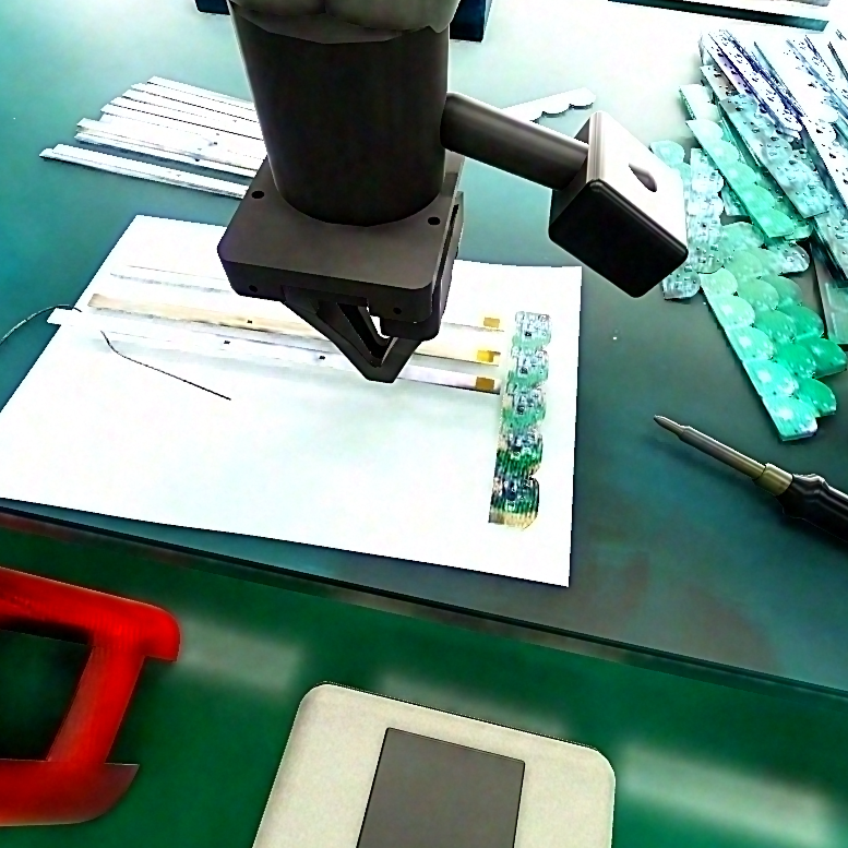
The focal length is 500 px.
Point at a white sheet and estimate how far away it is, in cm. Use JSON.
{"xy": [306, 489], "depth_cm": 23.9}
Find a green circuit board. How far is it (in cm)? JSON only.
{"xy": [527, 372], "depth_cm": 27.4}
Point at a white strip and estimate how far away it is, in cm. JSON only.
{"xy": [169, 334], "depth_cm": 25.6}
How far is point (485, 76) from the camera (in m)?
0.420
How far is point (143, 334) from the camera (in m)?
0.255
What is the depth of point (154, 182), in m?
0.340
